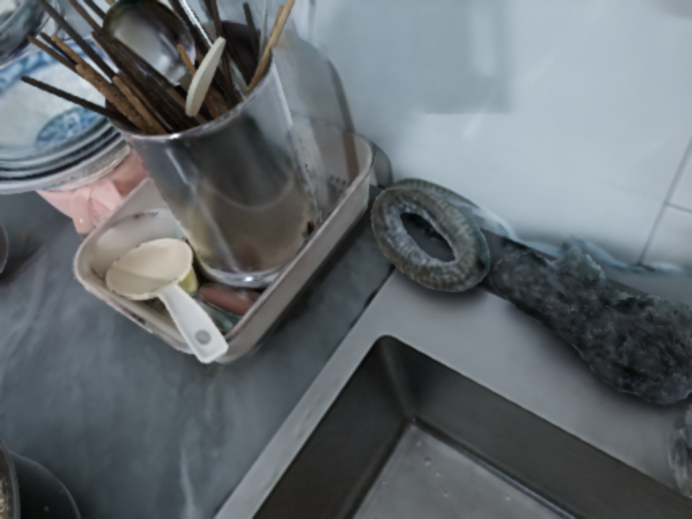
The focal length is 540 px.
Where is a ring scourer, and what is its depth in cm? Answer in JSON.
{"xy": [476, 257], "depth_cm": 41.9}
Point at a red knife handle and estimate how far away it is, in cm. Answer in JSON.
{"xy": [225, 303], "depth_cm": 46.1}
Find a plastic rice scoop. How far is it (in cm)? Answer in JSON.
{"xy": [149, 258], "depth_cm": 50.3}
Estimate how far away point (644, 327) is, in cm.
35.2
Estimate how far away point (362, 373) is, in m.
0.43
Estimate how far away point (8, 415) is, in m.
0.46
